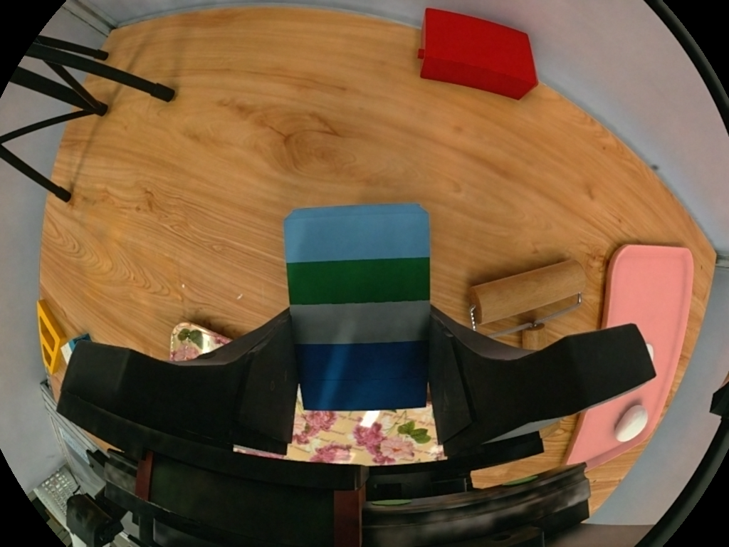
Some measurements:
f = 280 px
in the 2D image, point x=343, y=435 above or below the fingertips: below
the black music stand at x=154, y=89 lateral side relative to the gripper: left
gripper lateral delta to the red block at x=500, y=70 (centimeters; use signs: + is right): 11.5
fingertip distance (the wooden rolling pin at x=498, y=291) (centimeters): 11.4
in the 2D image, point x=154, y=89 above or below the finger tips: above
